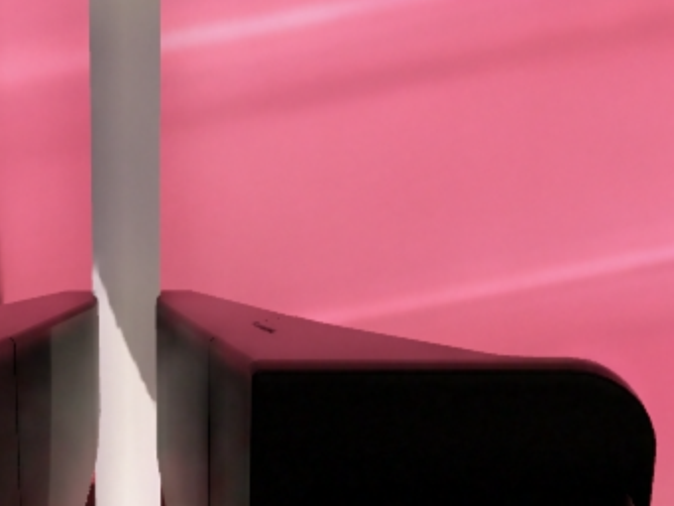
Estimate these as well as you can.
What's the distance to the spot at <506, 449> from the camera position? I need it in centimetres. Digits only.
13.3
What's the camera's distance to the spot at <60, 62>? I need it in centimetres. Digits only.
22.0
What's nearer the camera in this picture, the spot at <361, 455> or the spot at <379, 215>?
spot at <361, 455>
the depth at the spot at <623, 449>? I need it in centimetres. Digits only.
13.3
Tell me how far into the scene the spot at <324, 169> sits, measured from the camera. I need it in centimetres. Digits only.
22.8
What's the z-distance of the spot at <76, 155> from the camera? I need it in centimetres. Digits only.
22.4
